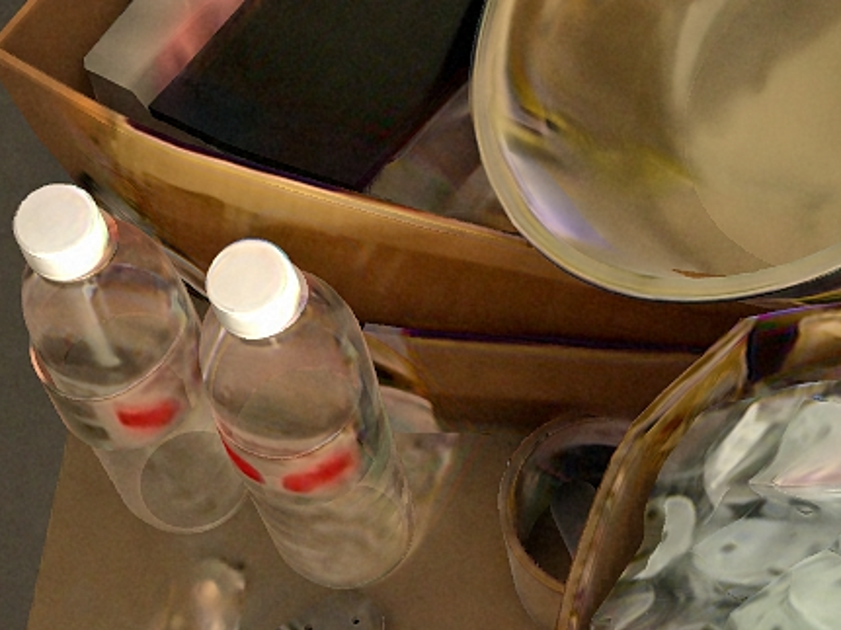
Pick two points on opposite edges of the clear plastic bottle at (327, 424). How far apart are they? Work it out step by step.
Real size ~ 6.3 cm
Opposite edges: (228, 454), (386, 407)
Size in pixels = sqrt((386 - 228)**2 + (454 - 407)**2) = 165 px
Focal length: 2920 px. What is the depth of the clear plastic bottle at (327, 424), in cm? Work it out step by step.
Distance = focal length * real size / size in pixels = 2920 * 6.3 / 165 = 111.5 cm
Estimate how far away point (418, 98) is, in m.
1.103
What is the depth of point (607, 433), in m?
1.196
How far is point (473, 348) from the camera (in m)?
1.128
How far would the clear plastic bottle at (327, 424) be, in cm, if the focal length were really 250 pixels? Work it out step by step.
Distance = focal length * real size / size in pixels = 250 * 6.3 / 165 = 9.5 cm
